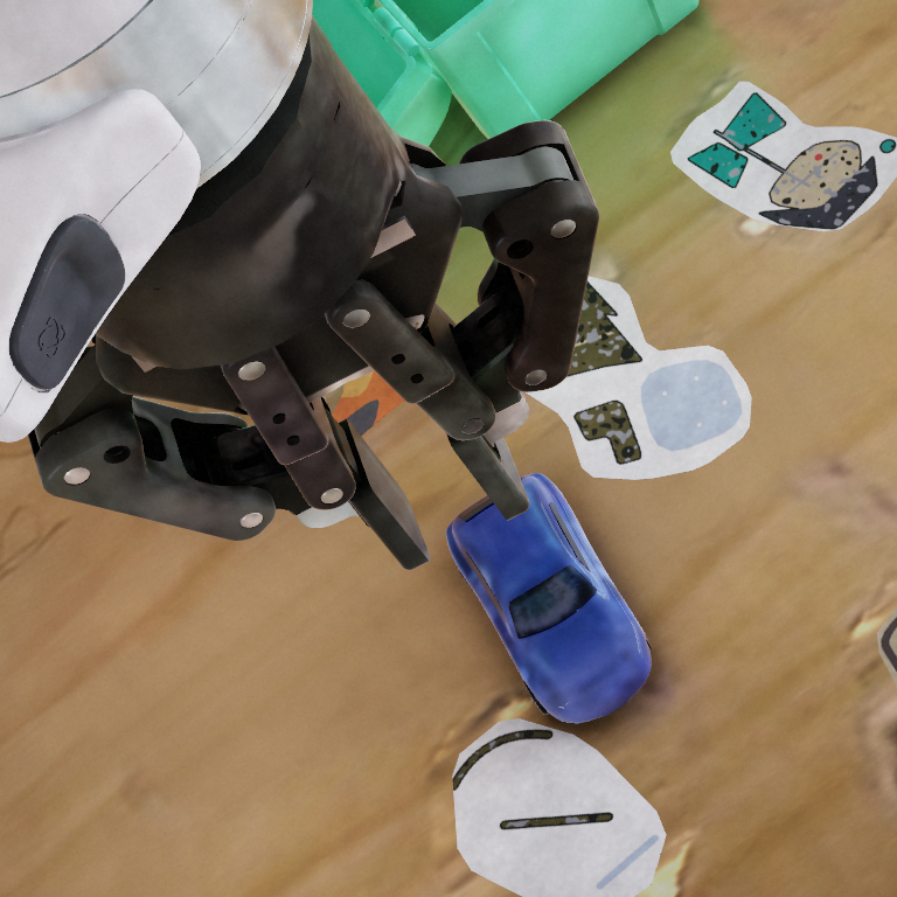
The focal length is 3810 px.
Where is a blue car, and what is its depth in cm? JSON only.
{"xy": [578, 609], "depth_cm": 96.0}
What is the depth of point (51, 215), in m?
0.686
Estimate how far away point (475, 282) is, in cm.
102.8
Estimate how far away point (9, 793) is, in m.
1.000
